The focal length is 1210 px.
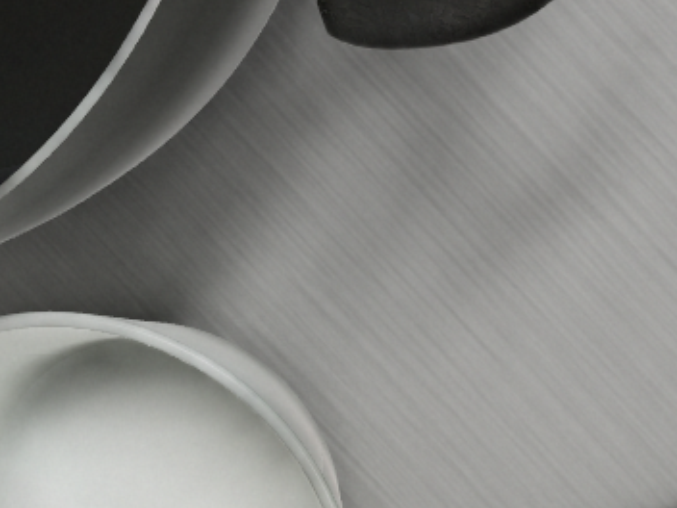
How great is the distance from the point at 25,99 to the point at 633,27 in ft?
0.527

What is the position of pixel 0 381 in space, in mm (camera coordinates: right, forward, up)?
(-89, 316, -34)

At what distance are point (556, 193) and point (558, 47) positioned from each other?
3.6 cm

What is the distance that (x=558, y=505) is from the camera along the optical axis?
0.319 metres

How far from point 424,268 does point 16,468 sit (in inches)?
5.08

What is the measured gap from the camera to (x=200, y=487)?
330mm

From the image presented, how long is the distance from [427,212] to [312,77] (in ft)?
0.151

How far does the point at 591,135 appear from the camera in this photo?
0.305 metres

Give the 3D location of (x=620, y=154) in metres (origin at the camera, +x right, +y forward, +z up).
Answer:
(0.071, 0.305, 0.025)

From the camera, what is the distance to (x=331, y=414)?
328 mm

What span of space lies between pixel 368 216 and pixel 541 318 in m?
0.052

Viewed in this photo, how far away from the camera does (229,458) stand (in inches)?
12.89

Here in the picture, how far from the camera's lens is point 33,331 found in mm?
278

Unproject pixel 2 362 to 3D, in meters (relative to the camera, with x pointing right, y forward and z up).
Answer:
(-0.085, 0.304, -0.028)

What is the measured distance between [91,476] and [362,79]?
13.3 centimetres

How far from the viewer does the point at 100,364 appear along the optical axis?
33.1 cm

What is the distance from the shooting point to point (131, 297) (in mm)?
334

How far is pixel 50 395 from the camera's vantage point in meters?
0.334
